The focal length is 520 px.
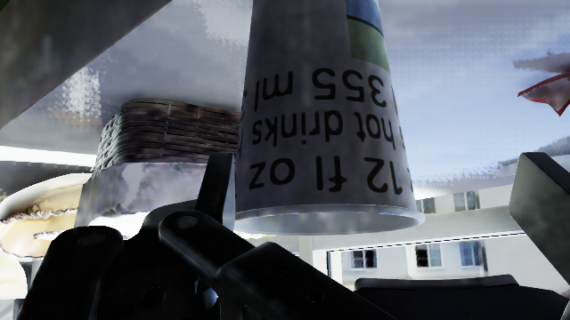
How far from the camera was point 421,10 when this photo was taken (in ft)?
0.902

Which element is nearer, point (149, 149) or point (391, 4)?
point (391, 4)

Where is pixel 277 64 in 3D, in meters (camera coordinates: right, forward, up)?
(-0.003, 0.215, 0.040)

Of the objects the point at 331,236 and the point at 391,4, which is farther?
the point at 331,236

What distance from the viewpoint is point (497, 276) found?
0.099m

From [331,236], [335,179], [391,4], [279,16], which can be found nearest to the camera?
[335,179]

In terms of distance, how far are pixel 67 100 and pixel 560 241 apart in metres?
0.350

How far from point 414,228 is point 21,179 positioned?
0.701 m

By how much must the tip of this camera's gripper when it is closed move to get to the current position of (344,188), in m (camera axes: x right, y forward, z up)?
(-0.005, 0.021, -0.009)

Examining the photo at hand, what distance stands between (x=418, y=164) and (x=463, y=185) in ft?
0.576

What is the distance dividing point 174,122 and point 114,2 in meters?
0.102

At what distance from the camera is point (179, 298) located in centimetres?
11.1

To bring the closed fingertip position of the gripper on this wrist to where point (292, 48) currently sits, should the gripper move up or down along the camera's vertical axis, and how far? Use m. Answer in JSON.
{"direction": "up", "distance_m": 0.047}

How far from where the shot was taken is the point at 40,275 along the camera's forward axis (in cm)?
9.3

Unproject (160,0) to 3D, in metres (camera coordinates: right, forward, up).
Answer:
(-0.063, 0.265, 0.082)

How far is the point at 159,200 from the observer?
35.2cm

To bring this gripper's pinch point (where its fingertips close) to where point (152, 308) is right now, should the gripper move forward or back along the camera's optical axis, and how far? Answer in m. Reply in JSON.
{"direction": "back", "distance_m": 0.061}

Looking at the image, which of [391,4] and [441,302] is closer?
[441,302]

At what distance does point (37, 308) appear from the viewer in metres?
0.085

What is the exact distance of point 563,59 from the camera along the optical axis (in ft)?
1.118

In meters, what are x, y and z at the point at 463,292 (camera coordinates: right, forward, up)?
(0.033, 0.095, -0.024)

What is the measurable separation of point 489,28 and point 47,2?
32.2 cm

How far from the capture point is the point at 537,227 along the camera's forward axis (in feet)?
0.477

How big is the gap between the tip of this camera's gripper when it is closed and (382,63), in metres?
0.071

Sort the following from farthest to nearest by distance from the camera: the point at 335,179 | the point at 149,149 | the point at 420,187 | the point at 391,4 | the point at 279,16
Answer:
the point at 420,187, the point at 149,149, the point at 391,4, the point at 279,16, the point at 335,179

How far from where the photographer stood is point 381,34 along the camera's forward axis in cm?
23.4

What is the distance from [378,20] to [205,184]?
0.139 metres
